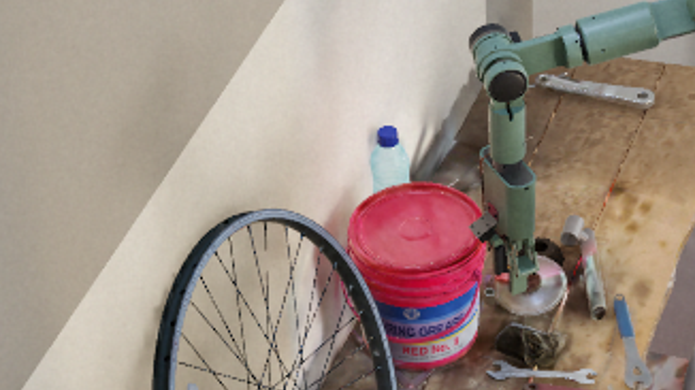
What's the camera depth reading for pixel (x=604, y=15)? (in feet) 9.0
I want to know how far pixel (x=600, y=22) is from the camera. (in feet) 9.0
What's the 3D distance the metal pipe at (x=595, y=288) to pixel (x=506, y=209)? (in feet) 1.3
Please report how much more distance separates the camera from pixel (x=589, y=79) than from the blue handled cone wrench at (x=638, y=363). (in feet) 1.7
